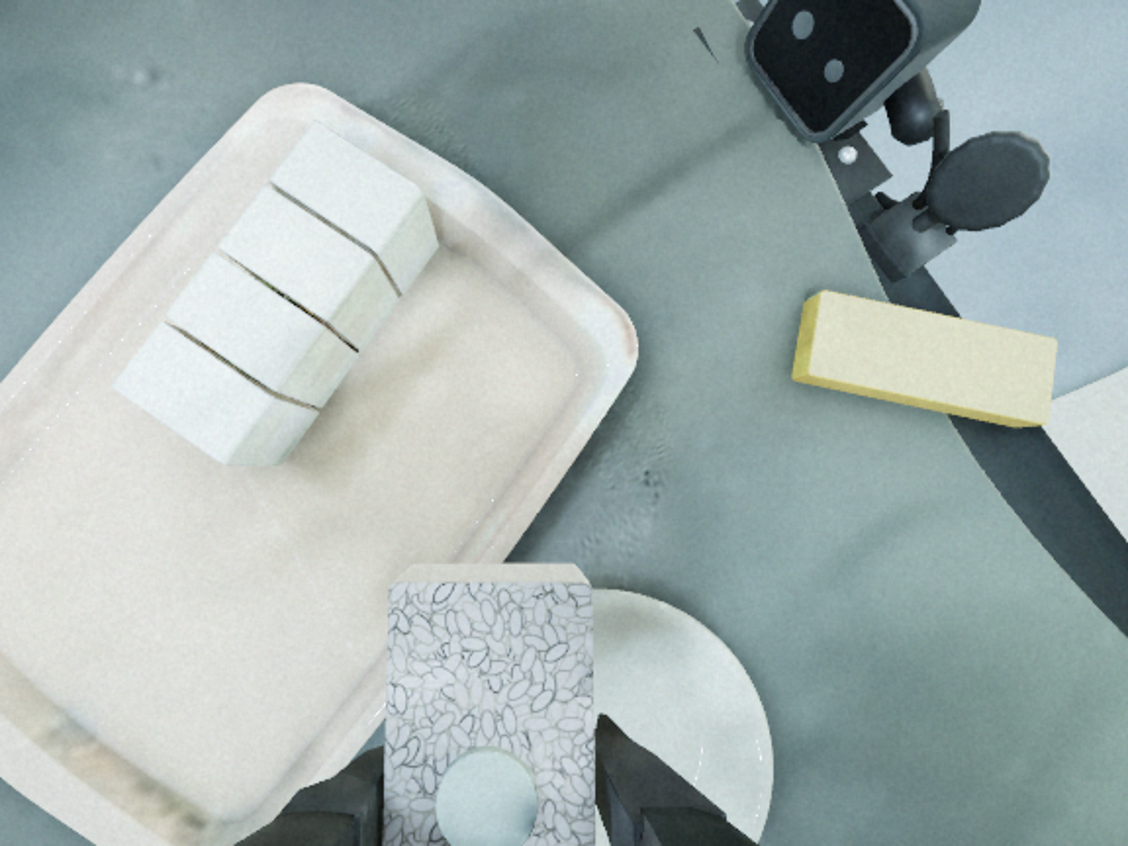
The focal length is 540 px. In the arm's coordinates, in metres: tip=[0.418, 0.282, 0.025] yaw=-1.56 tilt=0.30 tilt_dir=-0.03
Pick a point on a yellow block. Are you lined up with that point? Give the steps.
Yellow block: pixel (915, 361)
Spot straight below the gripper: (496, 664)
Error right in the image ≈ 0.133 m
Error up in the image ≈ 0.094 m
Image right, in the arm's axes = (cos(yaw), sin(yaw)) = (cos(-1.56), sin(-1.56)) = (0.011, -1.000)
Image up, in the arm's axes = (-sin(yaw), cos(yaw)) = (1.000, 0.011)
Move = error right × image right + error up × image up = 0.133 × (0.011, -1.000) + 0.094 × (1.000, 0.011) = (0.095, -0.132) m
Target = tip + move = (0.418, 0.282) + (0.095, -0.132) = (0.513, 0.150) m
Distance to move = √(0.095² + (-0.132)²) = 0.163 m
Lined up (within 0.02 m)? 0.163 ≥ 0.02, so no
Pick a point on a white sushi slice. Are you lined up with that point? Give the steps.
White sushi slice: pixel (318, 171)
Spot straight below the gripper: (496, 664)
Error right in the image ≈ -0.048 m
Error up in the image ≈ 0.139 m
Image right, in the arm's axes = (cos(yaw), sin(yaw)) = (cos(-1.56), sin(-1.56)) = (0.011, -1.000)
Image up, in the arm's axes = (-sin(yaw), cos(yaw)) = (1.000, 0.011)
Move = error right × image right + error up × image up = -0.048 × (0.011, -1.000) + 0.139 × (1.000, 0.011) = (0.138, 0.050) m
Target = tip + move = (0.418, 0.282) + (0.138, 0.050) = (0.556, 0.332) m
Distance to move = √(0.138² + 0.050²) = 0.147 m
Lined up (within 0.02 m)? 0.147 ≥ 0.02, so no
